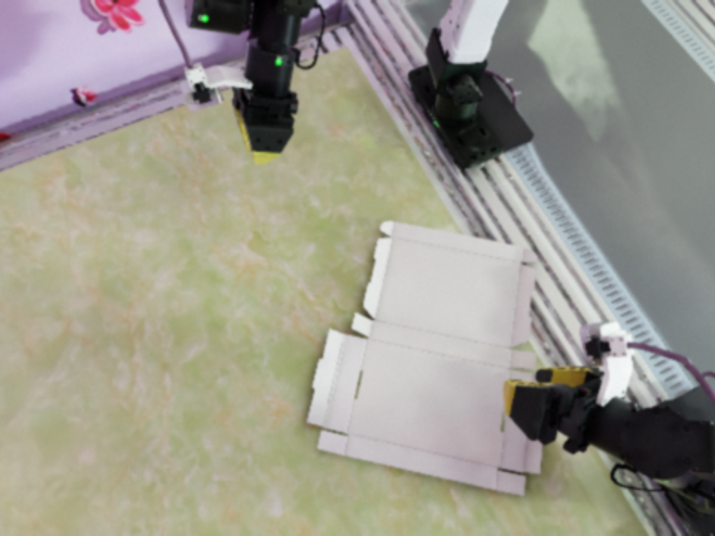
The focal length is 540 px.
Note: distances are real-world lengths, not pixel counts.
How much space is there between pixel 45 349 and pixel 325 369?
383 mm

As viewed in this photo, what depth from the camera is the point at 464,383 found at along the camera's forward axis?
72.2cm

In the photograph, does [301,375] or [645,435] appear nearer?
[645,435]

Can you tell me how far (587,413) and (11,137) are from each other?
0.980 meters

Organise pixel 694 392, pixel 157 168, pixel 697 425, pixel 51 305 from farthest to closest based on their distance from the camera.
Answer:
pixel 157 168 > pixel 51 305 > pixel 694 392 > pixel 697 425

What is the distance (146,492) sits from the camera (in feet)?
2.212

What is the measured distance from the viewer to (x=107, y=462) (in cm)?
68.7

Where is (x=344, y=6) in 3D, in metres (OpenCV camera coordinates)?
(-0.023, -0.487, 1.011)

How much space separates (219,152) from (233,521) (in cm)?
53.5

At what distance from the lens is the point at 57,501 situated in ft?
2.199

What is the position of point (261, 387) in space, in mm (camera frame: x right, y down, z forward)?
(-127, 159, 722)

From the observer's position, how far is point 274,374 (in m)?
0.729

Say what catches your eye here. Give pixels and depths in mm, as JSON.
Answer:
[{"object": "unfolded white box", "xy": [461, 340], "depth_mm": 743}]

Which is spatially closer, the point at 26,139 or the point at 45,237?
the point at 45,237

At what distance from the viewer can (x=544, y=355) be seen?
0.758 m

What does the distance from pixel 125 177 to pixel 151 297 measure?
0.206 m

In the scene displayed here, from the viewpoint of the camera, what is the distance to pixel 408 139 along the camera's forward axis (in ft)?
2.933

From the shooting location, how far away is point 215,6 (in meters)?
0.569
